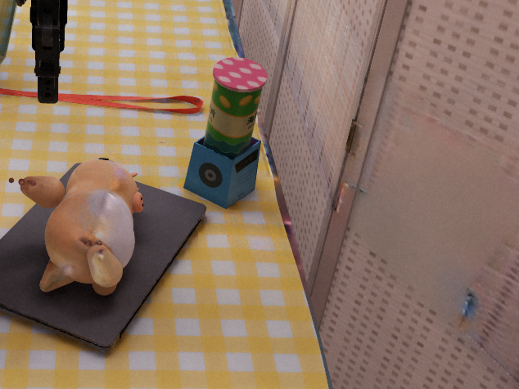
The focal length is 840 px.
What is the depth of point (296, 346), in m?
1.002
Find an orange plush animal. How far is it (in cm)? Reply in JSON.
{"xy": [92, 231], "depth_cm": 97.3}
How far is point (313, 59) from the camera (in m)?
1.477
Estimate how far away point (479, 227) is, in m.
1.129
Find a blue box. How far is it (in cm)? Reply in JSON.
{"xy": [207, 183], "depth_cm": 120.7}
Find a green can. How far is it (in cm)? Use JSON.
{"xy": [224, 127], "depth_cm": 113.3}
